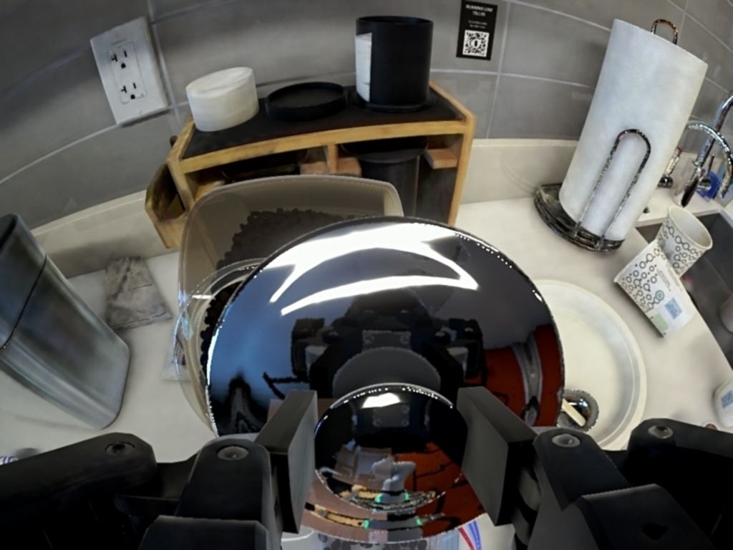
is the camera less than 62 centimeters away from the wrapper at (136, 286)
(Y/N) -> Y
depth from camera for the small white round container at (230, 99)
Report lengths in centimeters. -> 24.2
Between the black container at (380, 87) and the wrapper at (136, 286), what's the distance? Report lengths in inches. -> 15.6
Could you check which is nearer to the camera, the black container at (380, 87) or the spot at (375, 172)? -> black container at (380, 87)
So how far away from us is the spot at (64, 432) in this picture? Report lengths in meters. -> 0.249
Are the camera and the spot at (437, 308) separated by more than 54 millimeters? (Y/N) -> Y
